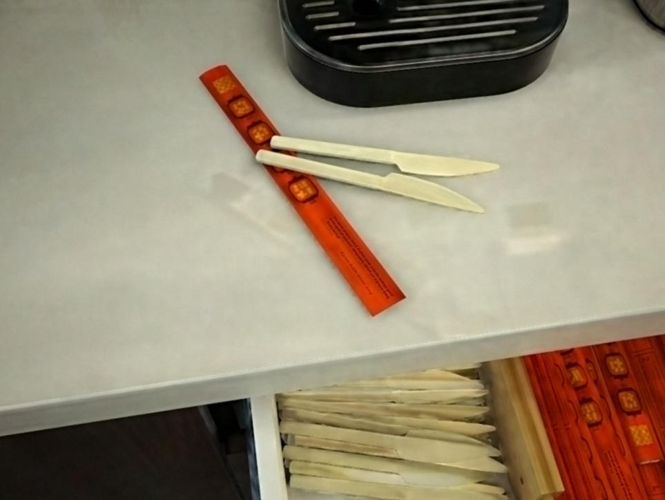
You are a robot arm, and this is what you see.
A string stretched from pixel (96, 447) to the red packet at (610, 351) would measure 0.381m.
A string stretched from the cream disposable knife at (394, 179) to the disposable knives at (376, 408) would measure 0.166m.
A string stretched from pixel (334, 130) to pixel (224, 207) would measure 0.095m.
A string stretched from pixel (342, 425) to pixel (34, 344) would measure 0.219m.
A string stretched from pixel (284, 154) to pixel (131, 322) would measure 0.144m.
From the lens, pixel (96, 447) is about 0.521m away.
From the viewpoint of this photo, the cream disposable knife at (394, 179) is 0.470m away.
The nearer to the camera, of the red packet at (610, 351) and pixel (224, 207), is pixel (224, 207).
